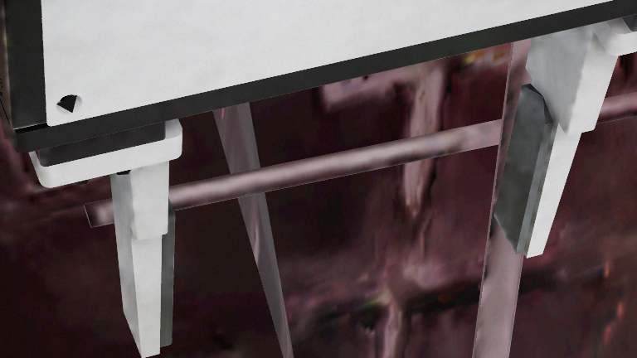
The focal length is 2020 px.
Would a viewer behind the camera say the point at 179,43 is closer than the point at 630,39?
Yes

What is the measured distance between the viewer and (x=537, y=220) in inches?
17.83

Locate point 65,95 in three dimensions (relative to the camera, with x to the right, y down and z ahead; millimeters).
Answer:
(-43, -14, 344)

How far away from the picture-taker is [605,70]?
1.357 ft

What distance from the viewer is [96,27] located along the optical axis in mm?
335

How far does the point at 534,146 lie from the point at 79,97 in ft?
0.414

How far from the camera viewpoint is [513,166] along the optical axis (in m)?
0.451

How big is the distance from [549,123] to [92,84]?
0.399 ft

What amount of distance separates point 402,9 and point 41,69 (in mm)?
66

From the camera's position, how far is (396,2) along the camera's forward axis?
1.172 feet

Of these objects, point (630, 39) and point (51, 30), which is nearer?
point (51, 30)

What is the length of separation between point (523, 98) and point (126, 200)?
0.094 meters

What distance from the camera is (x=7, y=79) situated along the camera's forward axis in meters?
0.338

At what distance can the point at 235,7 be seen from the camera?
0.343 meters

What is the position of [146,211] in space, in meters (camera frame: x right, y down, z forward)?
(-0.034, 0.006, 0.393)

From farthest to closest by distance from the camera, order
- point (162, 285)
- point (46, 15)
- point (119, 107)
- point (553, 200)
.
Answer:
point (553, 200) → point (162, 285) → point (119, 107) → point (46, 15)

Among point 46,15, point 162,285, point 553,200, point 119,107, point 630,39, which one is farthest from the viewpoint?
point 553,200

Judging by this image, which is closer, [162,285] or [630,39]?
[630,39]

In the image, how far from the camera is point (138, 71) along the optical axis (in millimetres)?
346

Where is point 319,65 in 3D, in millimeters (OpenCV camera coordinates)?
(0, -20, 362)

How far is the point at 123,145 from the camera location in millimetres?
364

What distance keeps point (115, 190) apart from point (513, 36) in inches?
3.45
